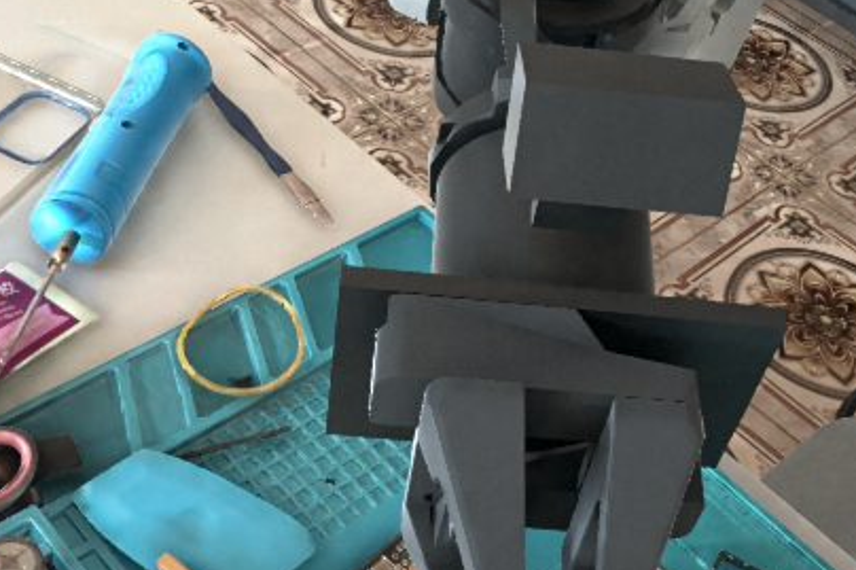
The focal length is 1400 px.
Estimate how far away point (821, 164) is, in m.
2.071
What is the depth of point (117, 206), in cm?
59.7
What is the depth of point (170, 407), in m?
0.545
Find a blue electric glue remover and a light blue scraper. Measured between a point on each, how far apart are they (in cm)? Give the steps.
Blue electric glue remover: pixel (157, 68), depth ≈ 65.4 cm
Light blue scraper: pixel (157, 492), depth ≈ 50.9 cm
Difference across the image ≈ 16.2 cm
Depth difference = 65.4 − 50.9 = 14.5 cm
Distance = √(difference across the image² + depth difference²) = √(16.2² + 14.5²) = 21.7 cm
